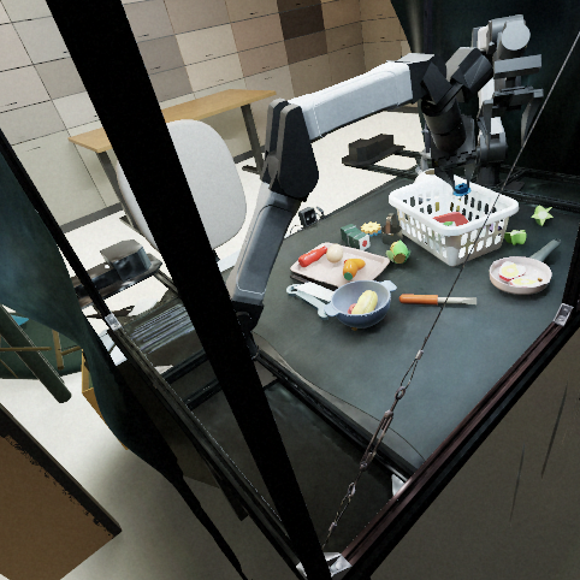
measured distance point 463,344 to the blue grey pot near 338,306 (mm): 260
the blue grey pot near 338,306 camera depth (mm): 850
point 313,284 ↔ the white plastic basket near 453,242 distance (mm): 328
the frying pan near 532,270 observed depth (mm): 831
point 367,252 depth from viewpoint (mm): 1051
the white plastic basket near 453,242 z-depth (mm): 867
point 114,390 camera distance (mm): 846
